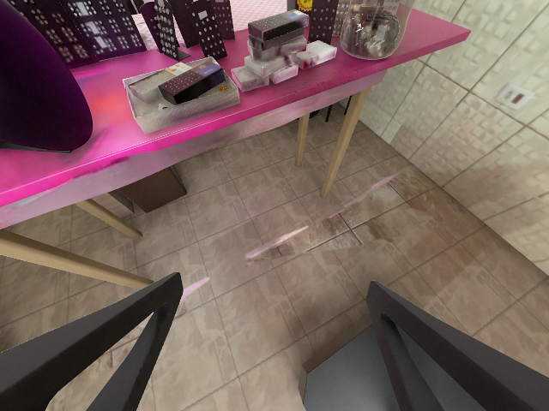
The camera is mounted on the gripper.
Which is nearer to the camera, would you say: the point at (436, 268) or the rectangular case at (152, 93)? Answer in a sentence.
Answer: Between the point at (436, 268) and the rectangular case at (152, 93), the one more in the foreground is the rectangular case at (152, 93).
Determine whether the large black stud display at (101, 33) or the black stud case at (289, 24) is closer to the camera. Answer in a sentence.
Answer: When the large black stud display at (101, 33) and the black stud case at (289, 24) are compared by distance to the camera, the closer is the black stud case.
depth from camera for the point at (194, 307)
Use centimeters. Answer in a sentence.
Answer: Along the camera's viewing axis, the point at (194, 307) is 111.5 centimeters out.
What's the camera depth reading for the point at (452, 89)? Use centimeters. Answer in a sentence.
Answer: The z-distance from the camera to the point at (452, 89) is 121.2 centimeters.
What distance is the point at (249, 244) from the camera at? Use centimeters. Answer in a sentence.
Answer: Measured from the camera, the point at (249, 244) is 130.1 centimeters away.
Where along the depth axis is the point at (462, 301), counting from the camera? Use centimeters. Answer in a sentence.
Answer: In camera coordinates, the point at (462, 301) has a depth of 111.2 centimeters.
Please report the distance between the lens and the point at (339, 223). Use centimeters. Answer in a sentence.
Answer: From where the picture was taken, the point at (339, 223) is about 136.7 centimeters away.
Along the viewing direction, how far away is the point at (21, 306)? Use centimeters. Answer in a sentence.
Answer: Looking through the camera, the point at (21, 306) is about 112.9 centimeters away.
